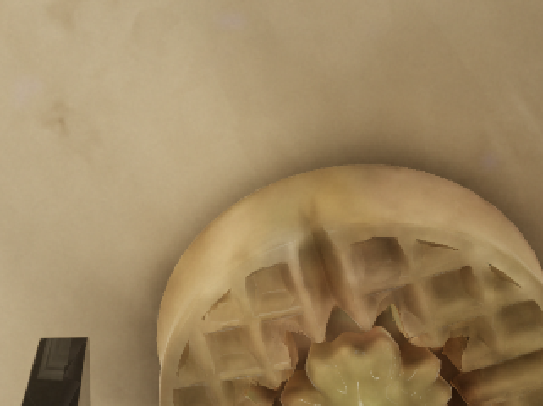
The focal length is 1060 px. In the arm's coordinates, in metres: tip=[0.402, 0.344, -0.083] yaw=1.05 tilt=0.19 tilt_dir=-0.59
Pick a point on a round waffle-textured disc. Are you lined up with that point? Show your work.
Round waffle-textured disc: at (366, 391)
Going straight down, the gripper lands at: (349, 310)
Offset right in the image ≈ 0.003 m
Offset up in the image ≈ -0.009 m
Image right, in the arm's axes = (cos(yaw), sin(yaw)) = (cos(1.05), sin(1.05)) = (0.498, 0.867)
Image up, in the arm's axes = (-sin(yaw), cos(yaw)) = (-0.867, 0.498)
Move = offset right * image right + offset up * image up = 0.003 * (0.498, 0.867) + (-0.009) * (-0.867, 0.498) = (0.009, -0.002) m
New position = tip + move = (0.402, 0.344) + (0.009, -0.002) = (0.411, 0.342) m
Distance to move = sqrt(0.009^2 + (-0.002)^2) = 0.009 m
Lined up (within 0.02 m)? 0.009 < 0.02, so yes
